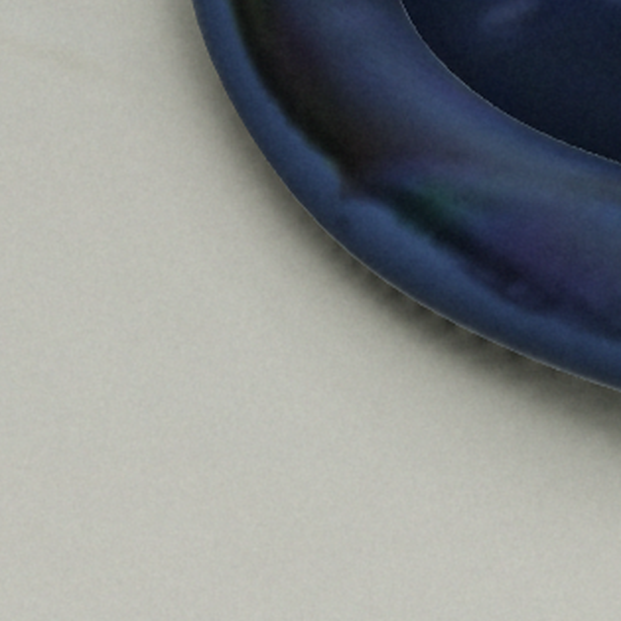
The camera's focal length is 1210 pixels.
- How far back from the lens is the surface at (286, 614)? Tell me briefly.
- Looks like 0.113 m.
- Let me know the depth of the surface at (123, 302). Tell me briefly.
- Looks like 0.121 m.
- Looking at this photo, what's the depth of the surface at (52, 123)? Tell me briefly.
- Depth: 0.126 m.
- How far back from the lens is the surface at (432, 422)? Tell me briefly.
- Around 0.126 m.
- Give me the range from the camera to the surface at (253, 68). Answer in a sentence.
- It's 0.122 m away.
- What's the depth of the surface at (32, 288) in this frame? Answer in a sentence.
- It's 0.119 m away.
